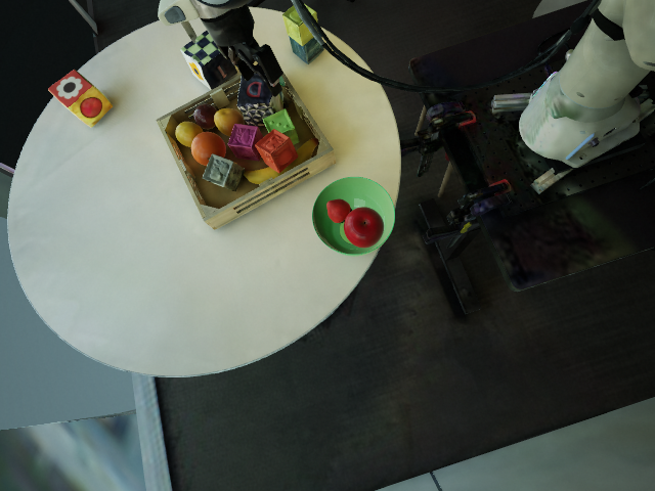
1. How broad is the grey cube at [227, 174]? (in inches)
3.0 inches
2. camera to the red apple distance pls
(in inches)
27.6 inches
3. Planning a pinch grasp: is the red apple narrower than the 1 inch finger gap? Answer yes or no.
no
